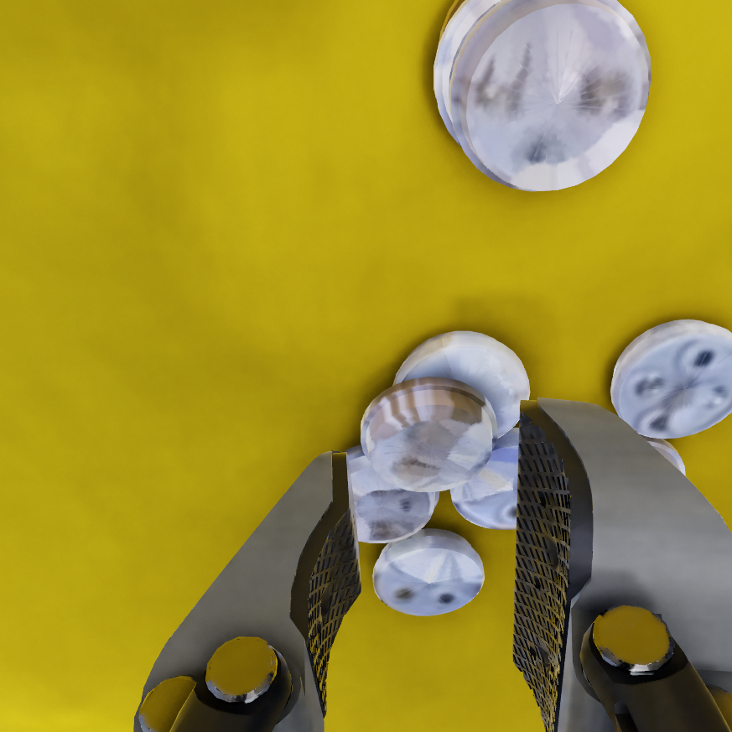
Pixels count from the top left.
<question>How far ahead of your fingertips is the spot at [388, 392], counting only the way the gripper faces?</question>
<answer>about 7 mm</answer>
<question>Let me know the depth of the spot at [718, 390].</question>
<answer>about 136 mm</answer>
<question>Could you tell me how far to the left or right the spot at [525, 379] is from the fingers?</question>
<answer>right 16 mm</answer>
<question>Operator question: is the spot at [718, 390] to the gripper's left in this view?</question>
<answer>no</answer>
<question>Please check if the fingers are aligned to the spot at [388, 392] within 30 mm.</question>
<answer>yes</answer>
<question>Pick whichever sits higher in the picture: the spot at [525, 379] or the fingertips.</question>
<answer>the spot at [525, 379]</answer>
